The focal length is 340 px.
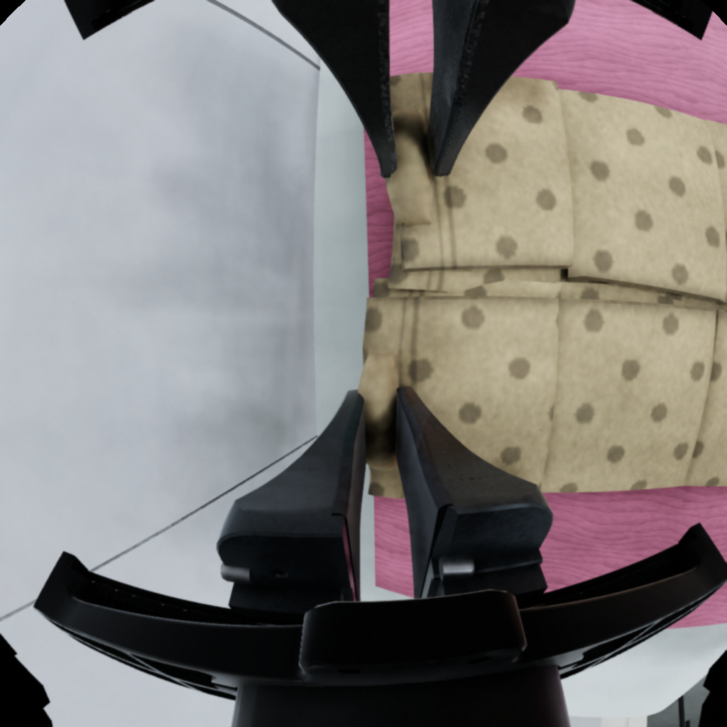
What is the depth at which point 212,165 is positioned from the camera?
0.640 feet

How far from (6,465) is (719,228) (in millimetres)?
349

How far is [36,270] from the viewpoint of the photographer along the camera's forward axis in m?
0.11

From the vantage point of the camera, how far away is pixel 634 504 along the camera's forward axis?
0.12m

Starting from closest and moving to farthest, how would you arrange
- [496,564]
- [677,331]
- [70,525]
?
[496,564] < [677,331] < [70,525]

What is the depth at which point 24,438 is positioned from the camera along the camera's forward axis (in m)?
0.11

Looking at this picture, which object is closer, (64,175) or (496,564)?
(496,564)

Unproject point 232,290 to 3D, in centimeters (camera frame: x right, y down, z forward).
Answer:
(-9.9, -5.6, 24.2)

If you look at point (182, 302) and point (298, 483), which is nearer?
point (298, 483)

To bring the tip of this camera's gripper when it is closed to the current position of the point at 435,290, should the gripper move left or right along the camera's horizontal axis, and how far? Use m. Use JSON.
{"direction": "right", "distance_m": 0.021}

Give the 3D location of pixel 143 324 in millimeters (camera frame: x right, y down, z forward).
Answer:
(-135, -24, 180)

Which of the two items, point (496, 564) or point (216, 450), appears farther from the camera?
point (216, 450)

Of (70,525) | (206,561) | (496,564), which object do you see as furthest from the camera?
(206,561)

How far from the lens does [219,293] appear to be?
0.23m

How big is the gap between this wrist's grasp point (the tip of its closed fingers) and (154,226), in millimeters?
175

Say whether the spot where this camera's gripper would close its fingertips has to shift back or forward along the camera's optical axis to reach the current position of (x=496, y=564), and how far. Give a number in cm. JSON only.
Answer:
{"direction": "back", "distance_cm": 6.6}

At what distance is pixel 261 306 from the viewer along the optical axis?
0.899 ft

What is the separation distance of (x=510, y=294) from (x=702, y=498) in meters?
0.15

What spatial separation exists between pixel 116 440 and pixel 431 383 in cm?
18.9

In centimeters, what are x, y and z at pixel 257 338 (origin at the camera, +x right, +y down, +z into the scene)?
(-8.9, -2.1, 27.7)

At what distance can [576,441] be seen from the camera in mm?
116

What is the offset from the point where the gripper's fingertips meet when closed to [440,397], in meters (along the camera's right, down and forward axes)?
(0.023, -0.004, 0.003)

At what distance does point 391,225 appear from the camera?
153mm

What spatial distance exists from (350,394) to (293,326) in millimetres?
220

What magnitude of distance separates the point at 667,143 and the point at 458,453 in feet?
0.48

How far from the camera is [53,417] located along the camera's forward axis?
131 mm

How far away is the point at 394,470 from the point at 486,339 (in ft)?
0.21
